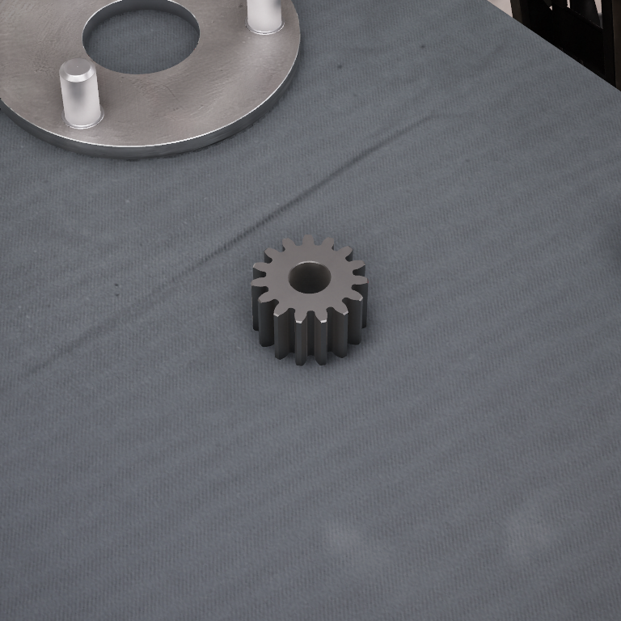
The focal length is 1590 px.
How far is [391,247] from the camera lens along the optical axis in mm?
616

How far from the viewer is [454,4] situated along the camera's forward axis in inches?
27.89

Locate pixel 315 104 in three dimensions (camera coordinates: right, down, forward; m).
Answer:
(0.002, -0.087, 0.667)

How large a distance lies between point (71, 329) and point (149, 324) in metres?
0.03

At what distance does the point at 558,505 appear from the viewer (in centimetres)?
54.0

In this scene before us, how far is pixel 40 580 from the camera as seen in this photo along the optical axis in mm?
522

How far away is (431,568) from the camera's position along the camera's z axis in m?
0.53

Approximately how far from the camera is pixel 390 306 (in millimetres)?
597

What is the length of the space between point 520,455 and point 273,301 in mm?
103

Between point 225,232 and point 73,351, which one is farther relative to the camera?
point 225,232

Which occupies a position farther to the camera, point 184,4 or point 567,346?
point 184,4

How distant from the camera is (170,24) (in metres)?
0.70

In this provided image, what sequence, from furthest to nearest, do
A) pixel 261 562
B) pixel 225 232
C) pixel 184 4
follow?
1. pixel 184 4
2. pixel 225 232
3. pixel 261 562

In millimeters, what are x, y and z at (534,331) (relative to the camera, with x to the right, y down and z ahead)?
(83, 8, 589)

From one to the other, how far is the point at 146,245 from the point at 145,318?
1.46 inches

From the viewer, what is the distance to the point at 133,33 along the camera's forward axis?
2.284 ft

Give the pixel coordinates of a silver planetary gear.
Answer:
[308,308]

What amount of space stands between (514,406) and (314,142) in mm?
152
